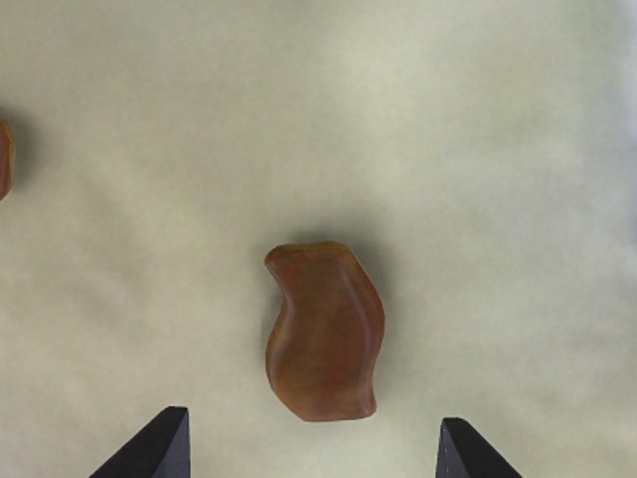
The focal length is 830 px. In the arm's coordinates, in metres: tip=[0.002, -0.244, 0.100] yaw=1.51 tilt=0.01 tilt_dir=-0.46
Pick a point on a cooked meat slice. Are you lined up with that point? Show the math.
Cooked meat slice: at (342, 299)
Spot straight below the gripper: (315, 385)
Error right in the image ≈ 0.003 m
Error up in the image ≈ 0.016 m
Image right, in the arm's axes = (cos(yaw), sin(yaw)) = (cos(1.51), sin(1.51)) = (0.061, 0.998)
Image up, in the arm's axes = (-sin(yaw), cos(yaw)) = (-0.998, 0.061)
Move = error right × image right + error up × image up = 0.003 × (0.061, 0.998) + 0.016 × (-0.998, 0.061) = (-0.016, 0.004) m
Goal = tip + move = (0.002, -0.244) + (-0.016, 0.004) = (-0.014, -0.240) m
Distance to move = √((-0.016)² + 0.004²) = 0.016 m
Lined up (within 0.02 m)? 0.016 < 0.02, so yes
